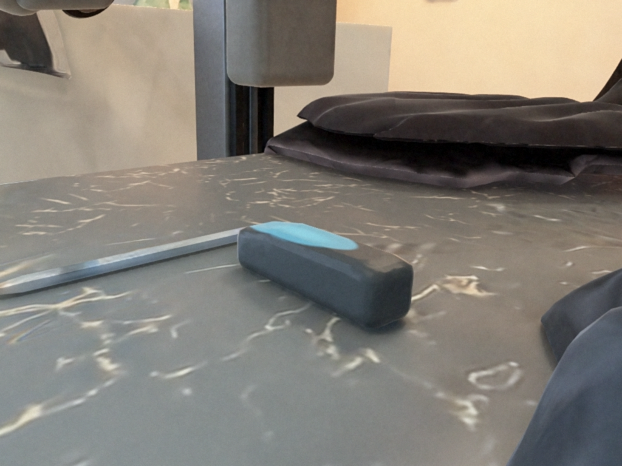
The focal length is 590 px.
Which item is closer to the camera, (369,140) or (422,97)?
(369,140)

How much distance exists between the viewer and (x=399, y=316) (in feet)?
0.77

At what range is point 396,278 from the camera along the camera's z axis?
22.6cm

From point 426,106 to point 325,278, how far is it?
13.25 inches

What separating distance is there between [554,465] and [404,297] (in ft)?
0.38

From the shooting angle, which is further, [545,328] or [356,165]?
[356,165]

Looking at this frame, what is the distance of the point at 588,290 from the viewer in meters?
0.21

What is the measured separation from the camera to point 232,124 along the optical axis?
39.69 inches

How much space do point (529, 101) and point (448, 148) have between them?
141 mm

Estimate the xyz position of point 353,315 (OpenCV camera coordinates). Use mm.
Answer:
(16, 32, 229)

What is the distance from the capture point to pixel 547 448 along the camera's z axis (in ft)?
0.41

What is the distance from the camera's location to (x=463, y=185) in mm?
472

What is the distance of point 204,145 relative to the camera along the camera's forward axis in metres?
1.07

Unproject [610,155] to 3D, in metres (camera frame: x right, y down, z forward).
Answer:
(0.258, -0.067, 0.512)

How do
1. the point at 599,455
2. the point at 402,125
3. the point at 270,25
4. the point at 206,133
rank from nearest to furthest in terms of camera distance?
the point at 599,455 < the point at 402,125 < the point at 270,25 < the point at 206,133

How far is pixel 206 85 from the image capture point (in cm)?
102.6

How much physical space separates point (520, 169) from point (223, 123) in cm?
63.1
